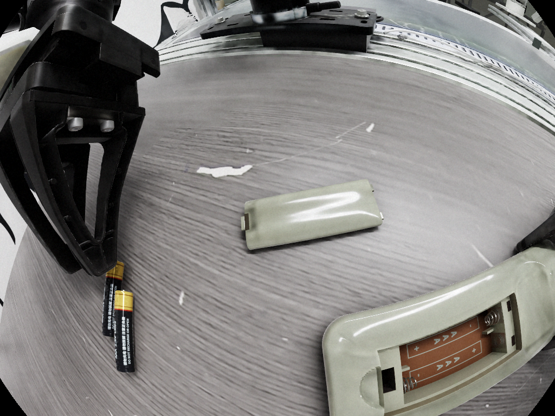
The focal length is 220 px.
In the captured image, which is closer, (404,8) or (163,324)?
(163,324)

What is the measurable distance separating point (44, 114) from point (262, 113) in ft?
0.415

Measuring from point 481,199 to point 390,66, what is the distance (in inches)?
5.35

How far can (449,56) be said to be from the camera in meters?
0.153

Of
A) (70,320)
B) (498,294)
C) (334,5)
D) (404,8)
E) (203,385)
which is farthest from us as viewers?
(404,8)

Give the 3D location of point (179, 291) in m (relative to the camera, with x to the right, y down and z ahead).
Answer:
(-0.047, 0.040, 0.095)

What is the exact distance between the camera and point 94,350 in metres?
0.084

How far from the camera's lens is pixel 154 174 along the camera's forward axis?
0.136 metres

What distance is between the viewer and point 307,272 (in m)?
0.090

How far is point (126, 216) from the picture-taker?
0.124m

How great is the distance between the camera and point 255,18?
0.172 meters

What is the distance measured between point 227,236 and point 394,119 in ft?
0.395

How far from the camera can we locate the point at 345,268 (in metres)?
0.087

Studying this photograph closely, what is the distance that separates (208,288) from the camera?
0.308 feet

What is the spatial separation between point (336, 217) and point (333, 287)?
29mm

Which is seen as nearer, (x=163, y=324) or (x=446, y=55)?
(x=163, y=324)

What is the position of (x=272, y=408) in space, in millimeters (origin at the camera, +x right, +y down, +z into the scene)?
(-2, 80, 65)

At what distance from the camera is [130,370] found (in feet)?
0.238

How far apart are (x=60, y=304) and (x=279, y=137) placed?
0.205 metres

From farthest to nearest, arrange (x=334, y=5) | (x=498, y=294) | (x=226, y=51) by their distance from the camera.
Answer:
(x=226, y=51) > (x=334, y=5) > (x=498, y=294)

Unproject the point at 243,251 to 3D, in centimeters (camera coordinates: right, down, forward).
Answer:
(-1.5, 2.0, 9.9)

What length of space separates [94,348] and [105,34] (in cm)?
16.1

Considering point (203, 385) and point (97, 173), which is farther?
point (97, 173)
